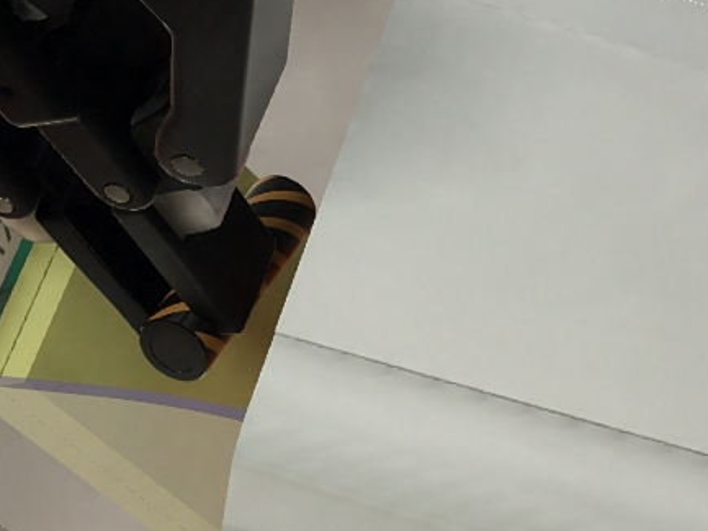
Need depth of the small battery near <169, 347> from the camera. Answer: 13.5 inches
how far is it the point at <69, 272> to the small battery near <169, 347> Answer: 1.6 inches
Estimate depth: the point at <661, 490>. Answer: 11.6 inches
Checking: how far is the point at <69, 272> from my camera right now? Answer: 14.7 inches
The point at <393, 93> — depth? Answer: 12.8 inches
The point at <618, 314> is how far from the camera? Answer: 12.1 inches
